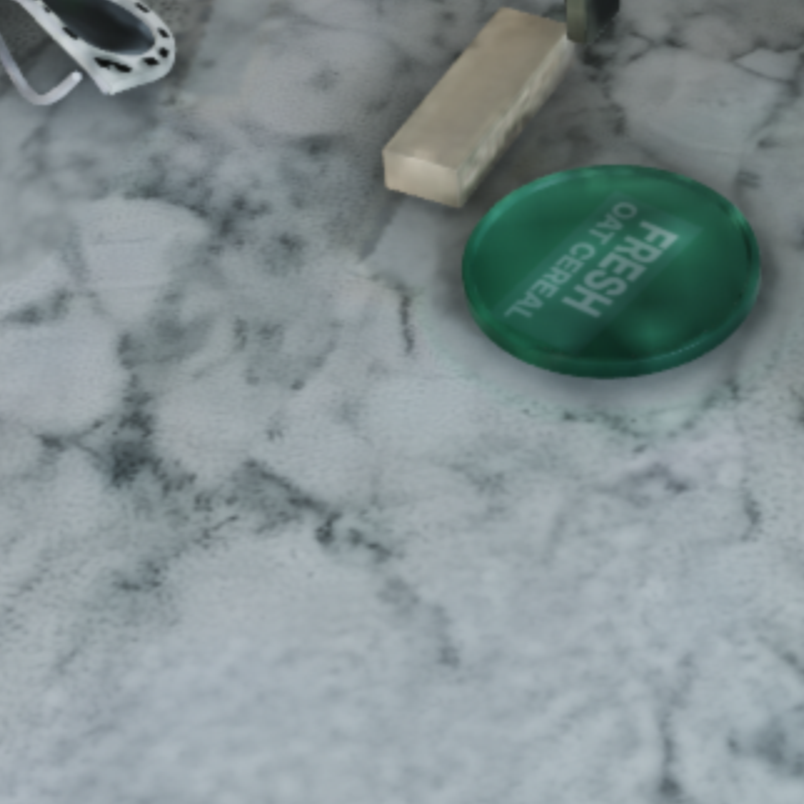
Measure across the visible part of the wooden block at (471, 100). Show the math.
Real size ≈ 2.8 cm
Edge pixels: (442, 77), (516, 136)
Size in pixels = √((516 - 442)² + (136 - 77)²) = 95 px
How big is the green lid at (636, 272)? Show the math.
Real size ≈ 8.5 cm
Edge pixels: (461, 272), (760, 272)
Size in pixels = 760 - 461 = 299 px
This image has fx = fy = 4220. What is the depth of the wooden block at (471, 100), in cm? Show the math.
Distance from the camera = focal length · real size / size in pixels = 4220 · 2.8 / 95 = 124.4 cm
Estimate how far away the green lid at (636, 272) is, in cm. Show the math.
Distance from the camera = focal length · real size / size in pixels = 4220 · 8.5 / 299 = 120.0 cm
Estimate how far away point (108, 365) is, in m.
1.19
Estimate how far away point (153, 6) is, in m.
1.31
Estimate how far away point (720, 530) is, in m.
1.12
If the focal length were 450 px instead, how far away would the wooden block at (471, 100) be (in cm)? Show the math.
Distance from the camera = focal length · real size / size in pixels = 450 · 2.8 / 95 = 13.3 cm
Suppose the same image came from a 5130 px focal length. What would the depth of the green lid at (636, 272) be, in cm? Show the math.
Distance from the camera = focal length · real size / size in pixels = 5130 · 8.5 / 299 = 145.8 cm
